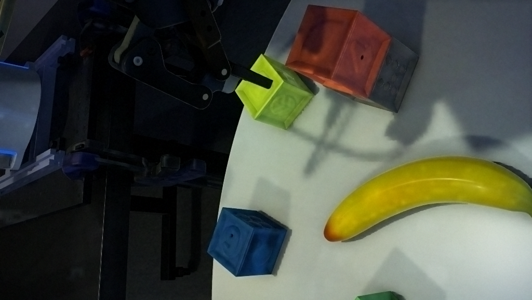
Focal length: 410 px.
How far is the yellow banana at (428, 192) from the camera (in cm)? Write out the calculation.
Actual size ≈ 14.4 cm
Edge pixels: (338, 204), (525, 181)
Size in pixels = √((525 − 338)² + (204 − 181)²) = 188 px
Depth = focal length × actual size / size in pixels = 410 × 14.4 / 188 = 31.4 cm
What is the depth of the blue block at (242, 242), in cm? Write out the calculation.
Actual size ≈ 7.4 cm
Edge pixels: (214, 232), (277, 255)
Size in pixels = √((277 − 214)² + (255 − 232)²) = 67 px
Depth = focal length × actual size / size in pixels = 410 × 7.4 / 67 = 45.3 cm
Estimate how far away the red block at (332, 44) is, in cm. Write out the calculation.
Actual size ≈ 7.5 cm
Edge pixels: (297, 31), (381, 63)
Size in pixels = √((381 − 297)² + (63 − 31)²) = 90 px
Depth = focal length × actual size / size in pixels = 410 × 7.5 / 90 = 34.2 cm
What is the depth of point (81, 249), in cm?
58.2
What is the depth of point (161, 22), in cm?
22.2
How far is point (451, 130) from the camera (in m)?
0.349
